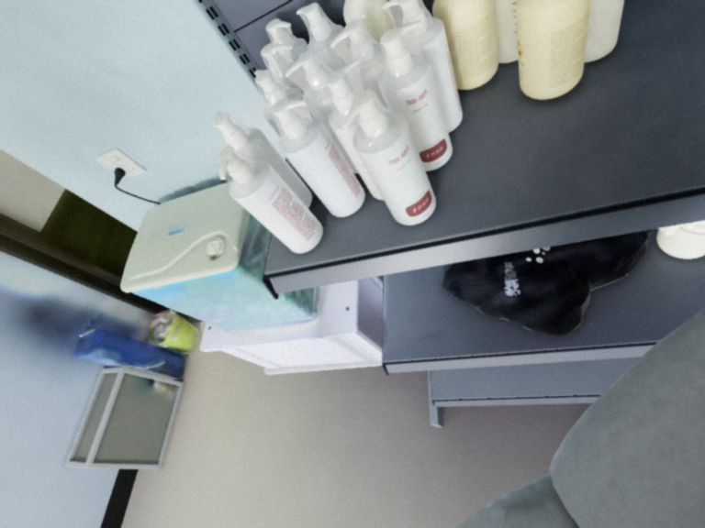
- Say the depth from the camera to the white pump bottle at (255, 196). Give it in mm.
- 410 millimeters
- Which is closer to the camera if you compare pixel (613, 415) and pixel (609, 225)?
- Pixel (613, 415)
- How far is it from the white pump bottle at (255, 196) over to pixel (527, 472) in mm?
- 1321 millimeters
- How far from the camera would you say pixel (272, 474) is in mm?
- 1576 millimeters
